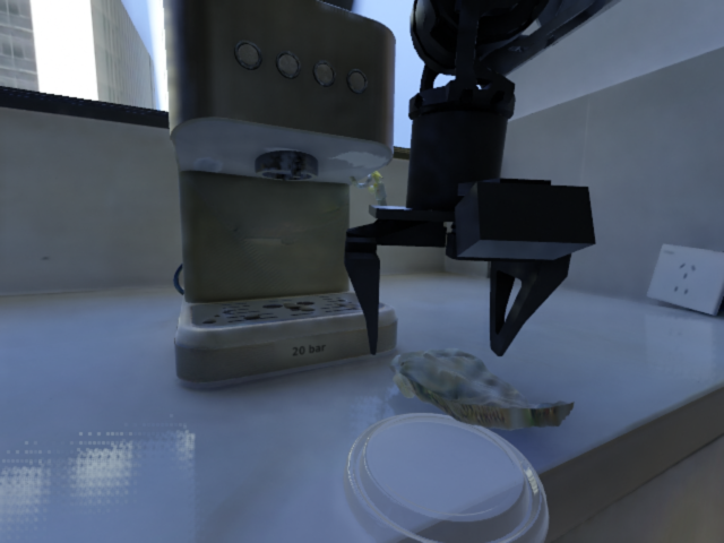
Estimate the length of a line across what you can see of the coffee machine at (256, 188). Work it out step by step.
Real span ~ 21.6 cm
Opposite edges: (178, 191), (384, 185)
Apparent span = sqrt((384 - 178)**2 + (191 - 185)**2) = 206 px
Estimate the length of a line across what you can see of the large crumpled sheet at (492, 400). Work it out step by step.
Real span ~ 10.1 cm
Opposite edges: (396, 356), (548, 426)
Apparent span = sqrt((548 - 396)**2 + (426 - 356)**2) = 167 px
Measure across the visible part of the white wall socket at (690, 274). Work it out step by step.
Real span ~ 8.5 cm
Opposite edges: (682, 306), (698, 248)
Apparent span = sqrt((698 - 682)**2 + (306 - 248)**2) = 60 px
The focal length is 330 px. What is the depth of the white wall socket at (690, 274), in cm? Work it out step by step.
Depth = focal length * real span / apparent span = 330 * 8.5 / 60 = 46.8 cm
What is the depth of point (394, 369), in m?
0.24
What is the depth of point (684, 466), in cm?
27.7
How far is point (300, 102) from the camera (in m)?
0.24
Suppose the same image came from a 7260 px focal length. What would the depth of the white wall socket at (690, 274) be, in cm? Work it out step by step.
Depth = focal length * real span / apparent span = 7260 * 8.5 / 60 = 1028.5 cm
